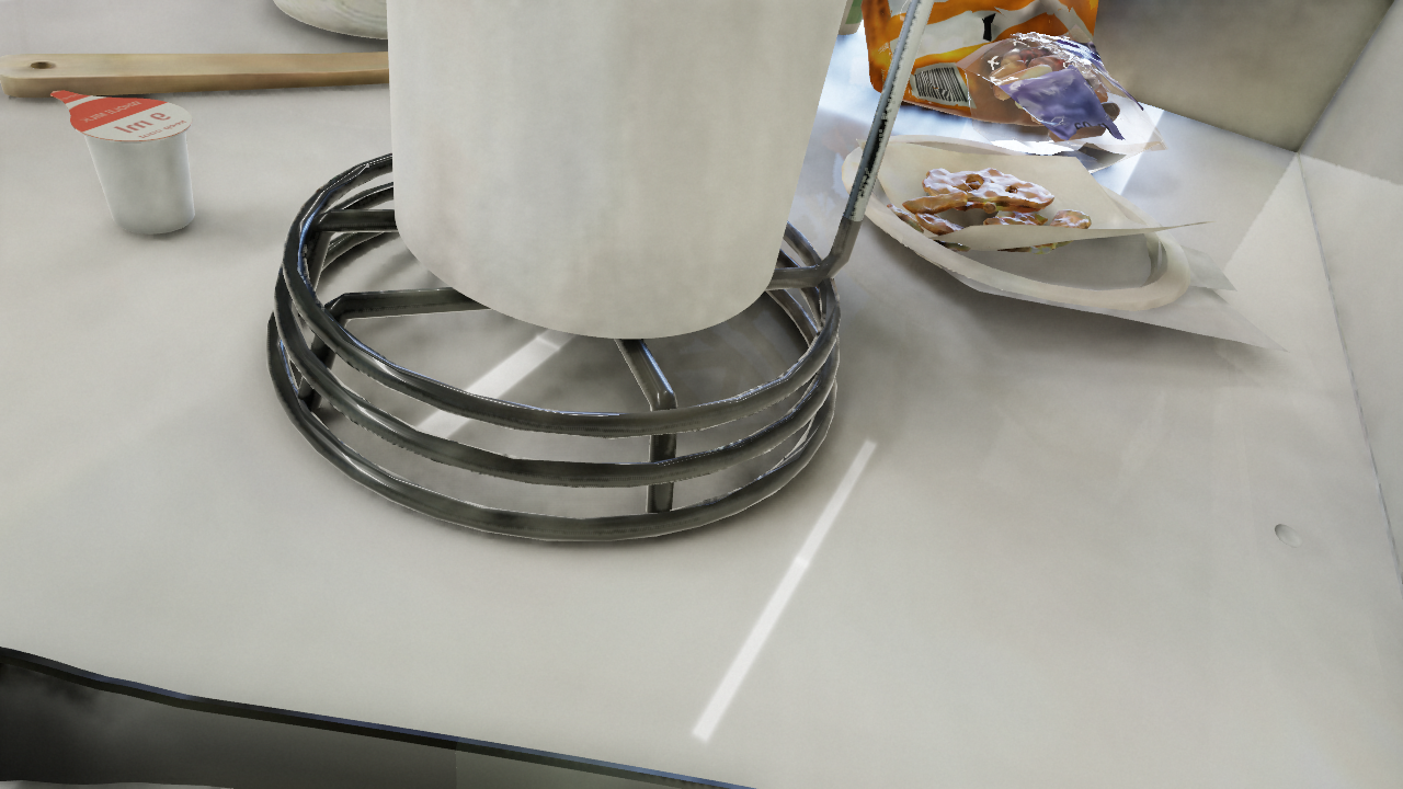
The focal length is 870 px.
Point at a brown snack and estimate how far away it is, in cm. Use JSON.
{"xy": [936, 185], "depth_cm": 38.1}
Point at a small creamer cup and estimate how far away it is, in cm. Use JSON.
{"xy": [149, 149], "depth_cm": 25.5}
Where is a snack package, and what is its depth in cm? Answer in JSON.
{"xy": [1034, 95], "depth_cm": 45.9}
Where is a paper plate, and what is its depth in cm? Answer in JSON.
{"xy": [1173, 258], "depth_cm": 36.7}
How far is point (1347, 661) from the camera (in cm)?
22.3
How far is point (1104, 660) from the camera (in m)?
0.209
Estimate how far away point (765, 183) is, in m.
0.203
